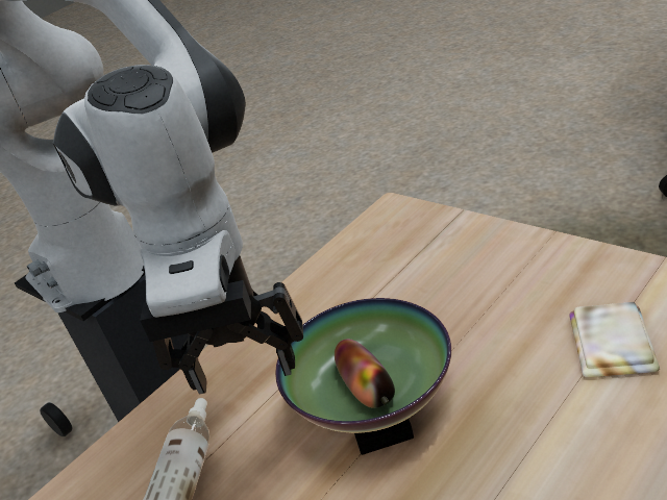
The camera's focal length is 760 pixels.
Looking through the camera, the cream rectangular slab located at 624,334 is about 86.2 cm away.
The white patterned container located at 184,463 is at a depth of 82.0 cm.
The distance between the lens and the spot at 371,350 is 91.1 cm.
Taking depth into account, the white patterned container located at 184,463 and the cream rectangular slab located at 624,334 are 51.0 cm apart.
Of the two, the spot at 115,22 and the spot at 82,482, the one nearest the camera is the spot at 115,22.
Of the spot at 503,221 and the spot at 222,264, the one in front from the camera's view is the spot at 222,264.
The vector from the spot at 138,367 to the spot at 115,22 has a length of 65.7 cm.
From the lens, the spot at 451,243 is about 111.1 cm away.
